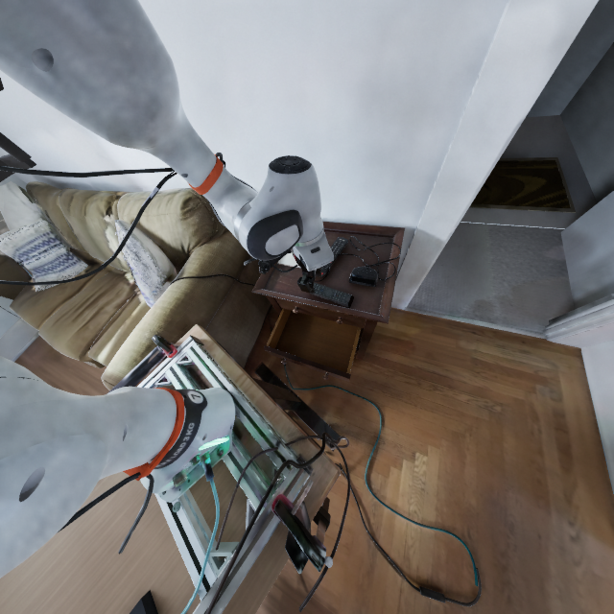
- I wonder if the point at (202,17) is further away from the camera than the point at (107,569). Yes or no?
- yes
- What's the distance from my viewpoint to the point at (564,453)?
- 838 millimetres
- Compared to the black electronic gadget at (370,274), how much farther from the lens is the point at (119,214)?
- 357 millimetres
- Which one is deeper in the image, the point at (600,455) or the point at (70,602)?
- the point at (600,455)
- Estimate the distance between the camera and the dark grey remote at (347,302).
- 638 millimetres
